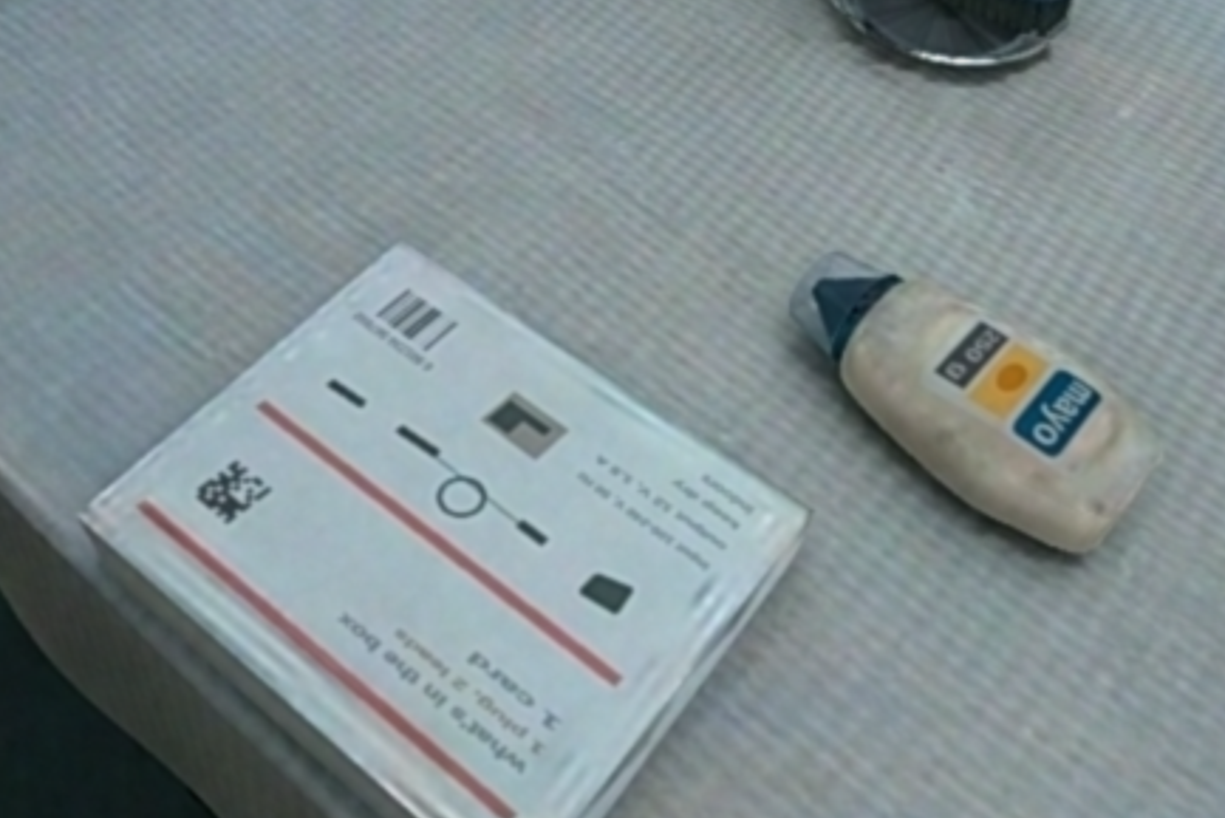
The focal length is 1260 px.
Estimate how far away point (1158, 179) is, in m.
0.620
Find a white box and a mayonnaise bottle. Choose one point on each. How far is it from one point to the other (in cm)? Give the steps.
White box: pixel (420, 479), depth ≈ 45.3 cm
Mayonnaise bottle: pixel (1002, 428), depth ≈ 47.6 cm
Gap across the image ≈ 21.7 cm
Depth gap = 47.6 − 45.3 = 2.3 cm
Total distance = √(gap across the image² + depth gap²) = √(21.7² + 2.3²) = 21.8 cm
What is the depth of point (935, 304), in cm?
51.2
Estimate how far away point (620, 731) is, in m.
0.396
